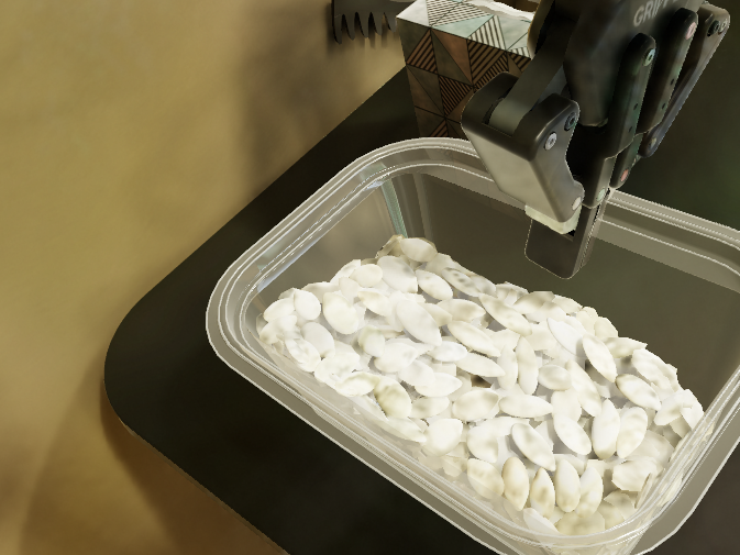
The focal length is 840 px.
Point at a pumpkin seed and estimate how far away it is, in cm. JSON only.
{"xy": [520, 436], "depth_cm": 28.3}
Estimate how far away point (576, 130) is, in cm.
28.3
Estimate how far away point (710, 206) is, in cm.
50.9
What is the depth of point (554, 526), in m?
0.260
